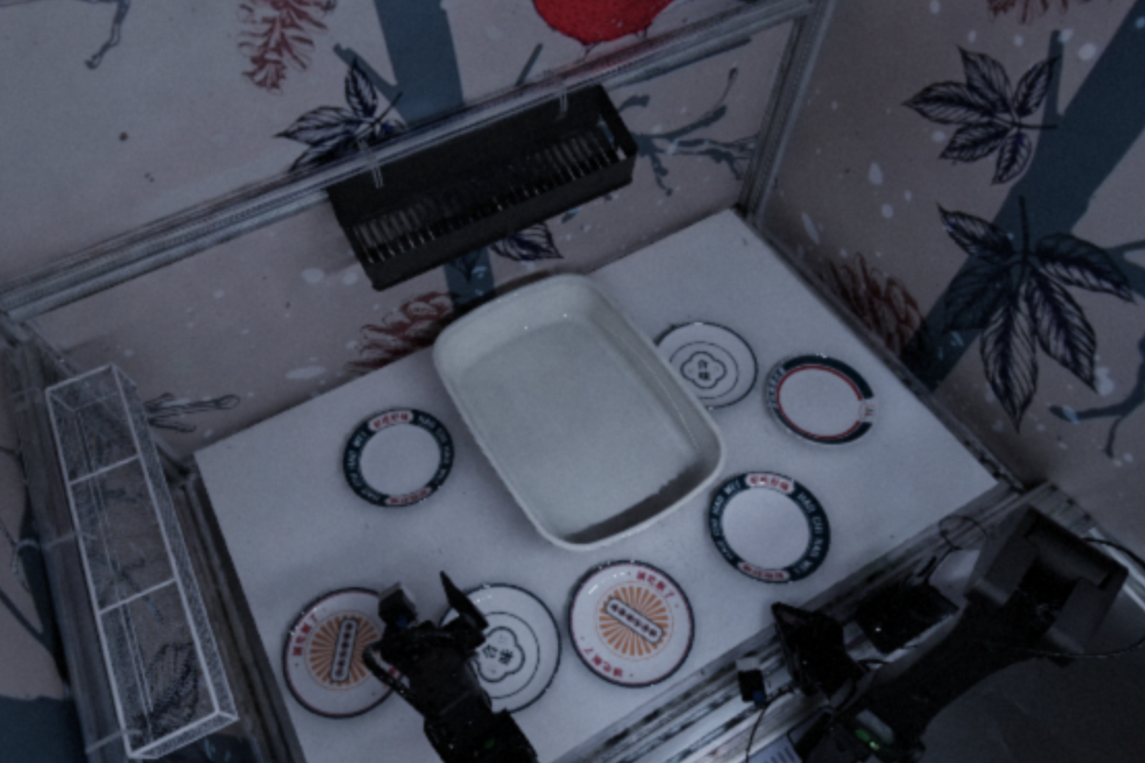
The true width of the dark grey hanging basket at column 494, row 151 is 13.6 cm.
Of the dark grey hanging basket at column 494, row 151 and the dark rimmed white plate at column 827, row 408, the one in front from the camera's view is the dark grey hanging basket.
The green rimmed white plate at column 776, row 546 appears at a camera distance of 103.4 cm.
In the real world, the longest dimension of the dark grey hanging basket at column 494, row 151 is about 40.7 cm.
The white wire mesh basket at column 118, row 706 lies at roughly 60.7 cm from the camera.
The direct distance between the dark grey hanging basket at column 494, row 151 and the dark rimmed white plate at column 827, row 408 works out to 67.3 cm.
